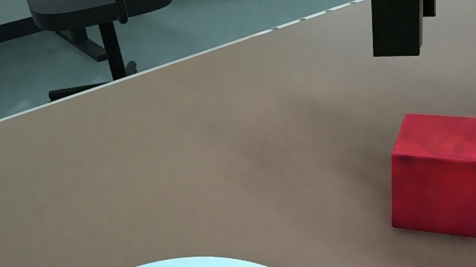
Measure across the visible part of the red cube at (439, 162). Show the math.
Real size ≈ 6.8 cm
Opposite edges: (432, 232), (444, 115)
Apparent size = √((444 - 432)² + (232 - 115)²) = 118 px
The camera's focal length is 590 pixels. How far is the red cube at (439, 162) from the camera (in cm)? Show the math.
Depth = focal length · real size / apparent size = 590 · 6.8 / 118 = 34.0 cm
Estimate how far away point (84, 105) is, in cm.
53.1
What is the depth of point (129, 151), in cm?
44.9
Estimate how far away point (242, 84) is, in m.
0.54
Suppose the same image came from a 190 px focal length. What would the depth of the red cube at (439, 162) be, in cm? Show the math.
Depth = focal length · real size / apparent size = 190 · 6.8 / 118 = 10.9 cm
